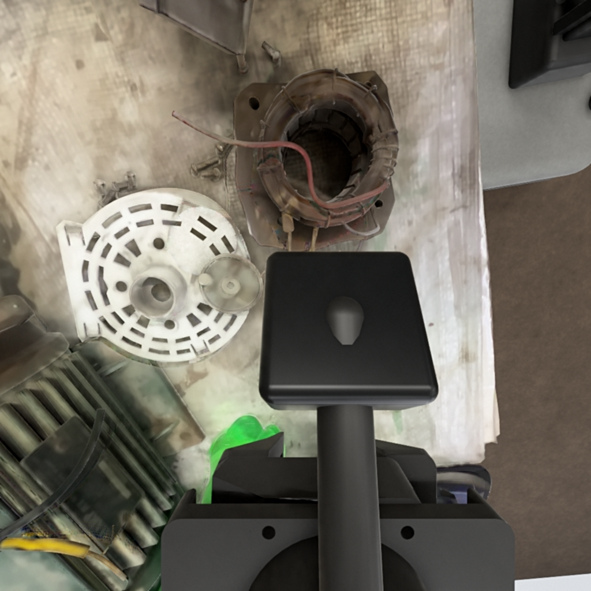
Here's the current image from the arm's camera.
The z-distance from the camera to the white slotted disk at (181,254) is 19 cm.
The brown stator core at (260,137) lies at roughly 13 cm from the camera.
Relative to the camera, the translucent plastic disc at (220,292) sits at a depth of 20 cm.
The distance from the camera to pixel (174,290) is 19 cm.
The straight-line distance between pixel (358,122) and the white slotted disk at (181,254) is 14 cm.
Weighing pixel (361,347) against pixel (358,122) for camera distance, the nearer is pixel (361,347).
